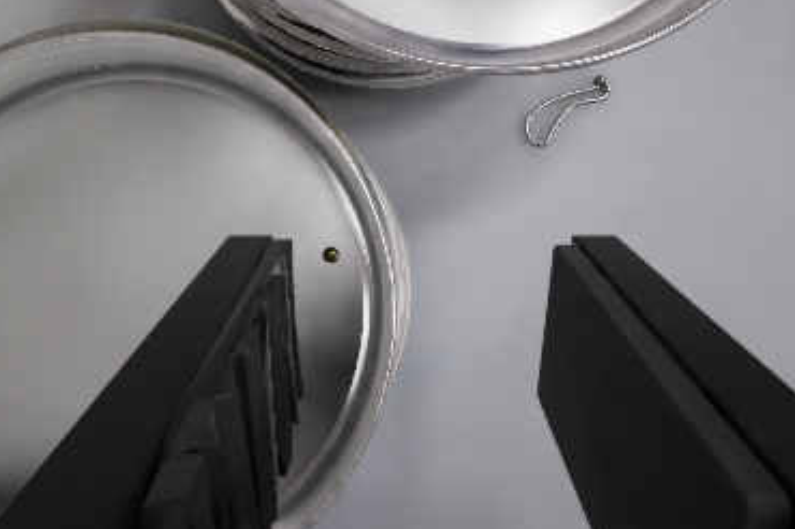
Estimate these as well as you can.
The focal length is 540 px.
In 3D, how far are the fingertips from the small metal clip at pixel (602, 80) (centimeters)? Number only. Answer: 17.3
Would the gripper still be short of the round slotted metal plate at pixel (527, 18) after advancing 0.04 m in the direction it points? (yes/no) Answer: yes
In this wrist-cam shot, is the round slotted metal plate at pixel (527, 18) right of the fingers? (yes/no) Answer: yes
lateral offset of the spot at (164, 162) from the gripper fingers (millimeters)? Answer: left 67
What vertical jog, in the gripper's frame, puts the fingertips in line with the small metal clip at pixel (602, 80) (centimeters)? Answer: up 2.2
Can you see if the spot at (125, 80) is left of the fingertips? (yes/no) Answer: yes
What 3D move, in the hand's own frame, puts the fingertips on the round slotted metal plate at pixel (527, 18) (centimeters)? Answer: right 2.7, then up 4.5, then forward 6.0
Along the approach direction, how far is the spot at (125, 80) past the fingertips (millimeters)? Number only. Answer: 82
